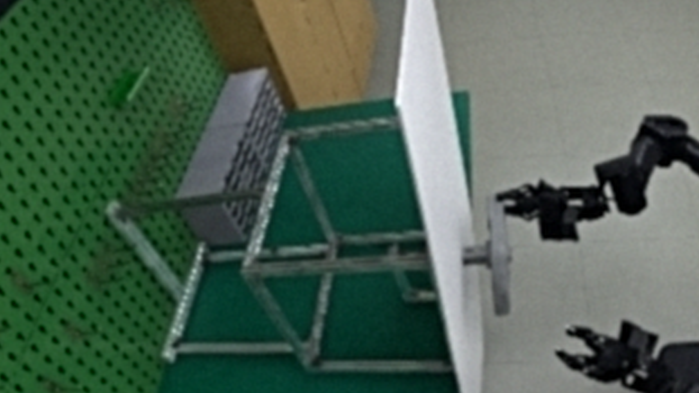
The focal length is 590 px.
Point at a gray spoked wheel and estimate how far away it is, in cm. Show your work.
Location: (500, 299)
Endpoints: (494, 193), (503, 316)
Size in pixels = √((503 - 494)² + (316 - 193)²) = 123 px
True size ≈ 28.1 cm
Distance = focal length · true size / size in pixels = 590 · 28.1 / 123 = 134.8 cm
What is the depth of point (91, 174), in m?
1.39
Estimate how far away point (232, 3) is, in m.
2.03
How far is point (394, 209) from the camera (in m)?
1.78
